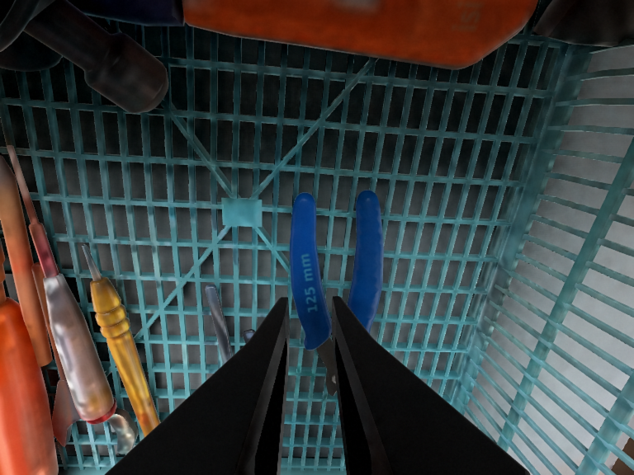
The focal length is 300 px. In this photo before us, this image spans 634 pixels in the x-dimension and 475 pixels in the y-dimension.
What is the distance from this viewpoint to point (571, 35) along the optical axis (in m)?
0.102

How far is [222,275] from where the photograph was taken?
148 millimetres

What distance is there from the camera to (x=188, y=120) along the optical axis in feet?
0.397

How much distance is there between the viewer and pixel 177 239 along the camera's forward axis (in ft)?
0.450

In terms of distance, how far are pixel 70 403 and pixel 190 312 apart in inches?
3.35

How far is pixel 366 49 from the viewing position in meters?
0.107

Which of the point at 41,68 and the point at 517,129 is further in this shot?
the point at 517,129

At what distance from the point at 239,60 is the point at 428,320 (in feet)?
0.488

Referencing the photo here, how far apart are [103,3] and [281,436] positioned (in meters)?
0.149

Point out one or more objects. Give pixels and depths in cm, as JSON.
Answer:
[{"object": "translucent screwdriver", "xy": [83, 385], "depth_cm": 14.6}, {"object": "light blue plastic basket", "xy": [479, 317], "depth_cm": 15.8}, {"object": "orange pencil", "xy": [33, 320], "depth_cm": 14.0}, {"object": "blue handled side cutters", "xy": [307, 299], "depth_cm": 14.1}]

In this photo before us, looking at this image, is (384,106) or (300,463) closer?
(384,106)

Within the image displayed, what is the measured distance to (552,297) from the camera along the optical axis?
12.1cm

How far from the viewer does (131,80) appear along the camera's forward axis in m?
0.097

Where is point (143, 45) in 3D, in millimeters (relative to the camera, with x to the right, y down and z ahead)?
(-65, -72, 112)

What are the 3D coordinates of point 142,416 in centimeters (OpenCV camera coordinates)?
(-9.2, 9.4, 15.7)

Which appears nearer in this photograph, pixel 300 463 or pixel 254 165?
pixel 254 165

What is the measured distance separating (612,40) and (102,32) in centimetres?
16.7

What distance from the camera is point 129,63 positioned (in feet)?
0.310
